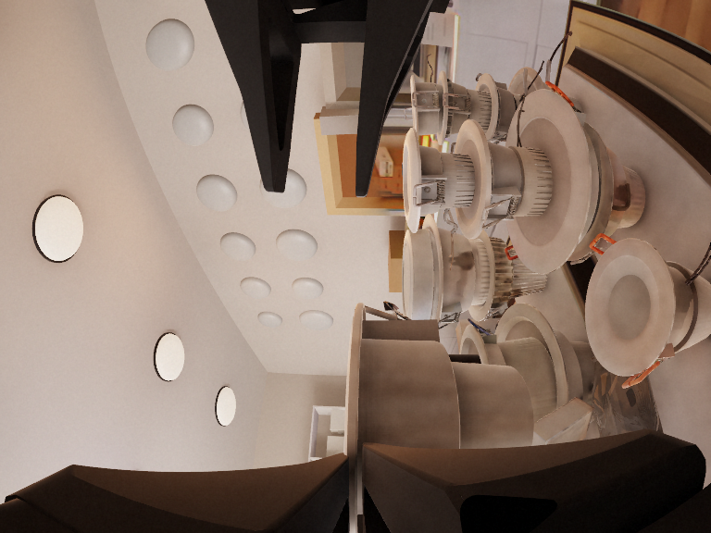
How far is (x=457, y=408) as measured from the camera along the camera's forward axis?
8.5cm

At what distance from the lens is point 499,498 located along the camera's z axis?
0.031 m

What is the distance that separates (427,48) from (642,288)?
1.693 metres

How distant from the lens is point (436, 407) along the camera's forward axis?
85 mm

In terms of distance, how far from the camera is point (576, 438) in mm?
192

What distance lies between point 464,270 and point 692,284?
11.55 inches

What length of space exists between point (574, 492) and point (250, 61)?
0.108 m

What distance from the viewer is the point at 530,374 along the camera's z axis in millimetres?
271

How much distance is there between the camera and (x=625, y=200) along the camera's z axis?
0.214 meters

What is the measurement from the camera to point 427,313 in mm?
423

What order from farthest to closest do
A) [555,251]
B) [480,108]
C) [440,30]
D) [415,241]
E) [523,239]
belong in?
[440,30], [415,241], [480,108], [523,239], [555,251]

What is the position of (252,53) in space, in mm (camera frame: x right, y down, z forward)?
(-30, -62, 79)

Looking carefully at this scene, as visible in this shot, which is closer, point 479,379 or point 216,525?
point 216,525

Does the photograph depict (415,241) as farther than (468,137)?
Yes

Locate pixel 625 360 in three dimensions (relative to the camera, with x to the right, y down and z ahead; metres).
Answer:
(0.174, 0.061, 0.155)

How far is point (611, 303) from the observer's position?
0.185 m

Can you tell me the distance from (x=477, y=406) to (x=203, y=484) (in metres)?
0.090
